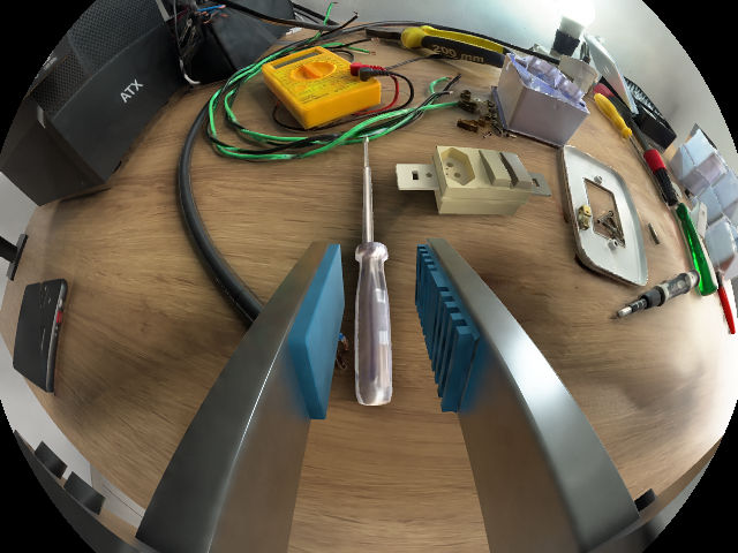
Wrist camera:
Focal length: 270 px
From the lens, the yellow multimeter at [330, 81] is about 180mm away.
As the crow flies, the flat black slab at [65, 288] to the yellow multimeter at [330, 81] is 322mm.
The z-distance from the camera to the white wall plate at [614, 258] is 144mm.
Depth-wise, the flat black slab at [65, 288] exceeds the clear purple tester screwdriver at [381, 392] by 30mm.
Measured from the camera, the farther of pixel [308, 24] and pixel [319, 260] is pixel [308, 24].
